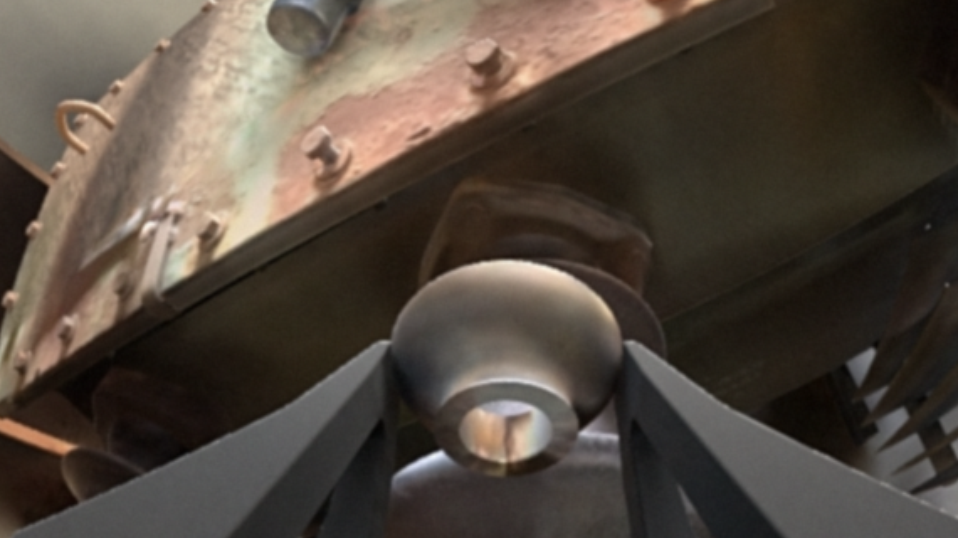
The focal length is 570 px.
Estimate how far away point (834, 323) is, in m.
0.708
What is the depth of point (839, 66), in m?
0.299
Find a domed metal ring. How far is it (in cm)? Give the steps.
Location: (568, 340)
Edges: (430, 284), (579, 433)
Apparent size = √((579 − 430)² + (433 − 284)²) = 211 px
True size ≈ 3.5 cm
Distance from the camera = focal length × true size / apparent size = 570 × 3.5 / 211 = 9.5 cm
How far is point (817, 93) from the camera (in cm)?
30.7
